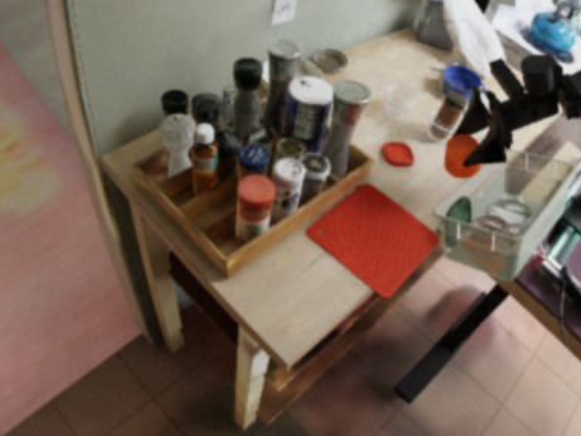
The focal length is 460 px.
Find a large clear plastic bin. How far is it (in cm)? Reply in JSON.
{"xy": [540, 193], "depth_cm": 100.3}
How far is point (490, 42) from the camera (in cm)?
122.8
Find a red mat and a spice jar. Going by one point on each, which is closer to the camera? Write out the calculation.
Red mat: at (357, 230), depth ~ 82.4 cm
Spice jar: at (259, 219), depth ~ 70.1 cm
Compare the depths: 70.1 < 82.4
Answer: spice jar
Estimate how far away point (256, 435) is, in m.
1.42
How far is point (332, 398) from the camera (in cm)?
154.1
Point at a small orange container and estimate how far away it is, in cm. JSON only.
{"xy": [459, 150], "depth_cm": 82.1}
